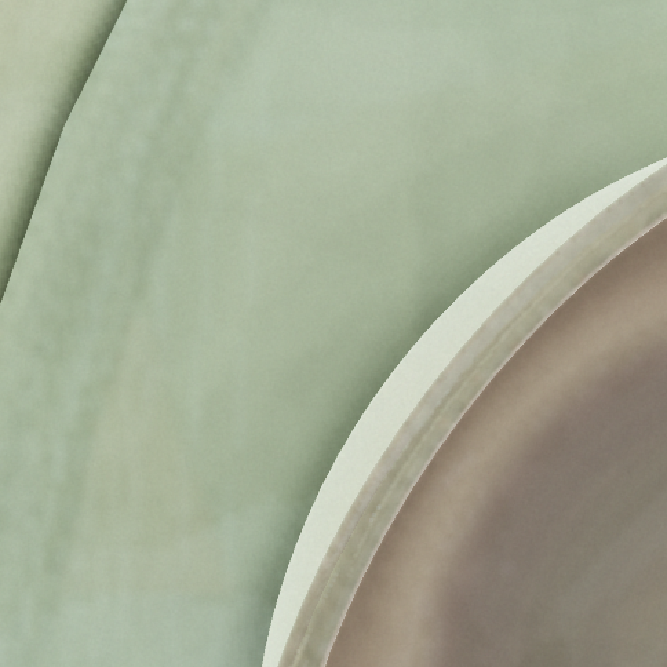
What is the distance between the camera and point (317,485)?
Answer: Approx. 14.5 centimetres
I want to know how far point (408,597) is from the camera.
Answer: Approx. 14.4 centimetres
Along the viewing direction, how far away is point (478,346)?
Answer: Approx. 10.1 centimetres
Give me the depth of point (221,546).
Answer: Approx. 14.1 centimetres
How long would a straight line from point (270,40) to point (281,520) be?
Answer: Approx. 4.1 centimetres
